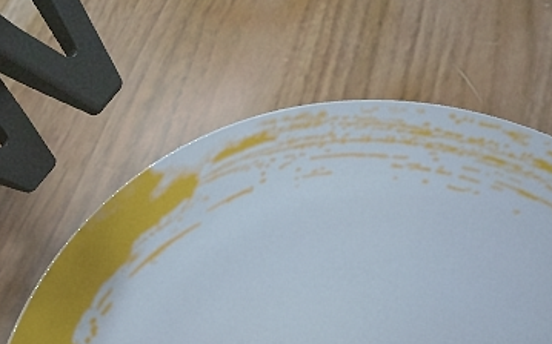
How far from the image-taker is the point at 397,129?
0.348 metres

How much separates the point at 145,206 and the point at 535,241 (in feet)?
0.436

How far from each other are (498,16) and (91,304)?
0.206 meters

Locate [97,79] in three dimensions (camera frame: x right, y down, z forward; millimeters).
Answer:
(-47, -25, 253)

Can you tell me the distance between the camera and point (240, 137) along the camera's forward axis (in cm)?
33.4

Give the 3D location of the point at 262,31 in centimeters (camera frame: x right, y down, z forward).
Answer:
(-0.5, -5.5, 37.9)

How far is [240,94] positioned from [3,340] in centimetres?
12.6

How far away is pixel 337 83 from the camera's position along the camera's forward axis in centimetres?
37.1

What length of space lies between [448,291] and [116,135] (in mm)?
127

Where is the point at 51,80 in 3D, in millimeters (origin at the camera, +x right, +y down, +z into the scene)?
(-57, -23, 242)

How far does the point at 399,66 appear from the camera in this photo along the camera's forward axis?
379mm

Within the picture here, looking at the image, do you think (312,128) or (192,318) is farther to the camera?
(312,128)

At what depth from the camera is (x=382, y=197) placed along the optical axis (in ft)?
1.108

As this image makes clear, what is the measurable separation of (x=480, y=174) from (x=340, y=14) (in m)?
0.089

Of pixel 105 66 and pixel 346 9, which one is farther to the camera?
pixel 346 9

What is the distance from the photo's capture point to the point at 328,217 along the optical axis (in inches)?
13.08

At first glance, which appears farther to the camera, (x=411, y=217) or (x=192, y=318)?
(x=411, y=217)

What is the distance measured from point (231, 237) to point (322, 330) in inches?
1.68

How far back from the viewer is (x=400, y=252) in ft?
1.089

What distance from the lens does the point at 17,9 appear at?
36.8 centimetres

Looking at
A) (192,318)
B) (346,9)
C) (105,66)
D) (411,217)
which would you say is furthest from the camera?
(346,9)

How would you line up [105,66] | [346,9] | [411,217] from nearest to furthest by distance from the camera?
1. [105,66]
2. [411,217]
3. [346,9]

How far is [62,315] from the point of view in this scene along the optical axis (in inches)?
11.51
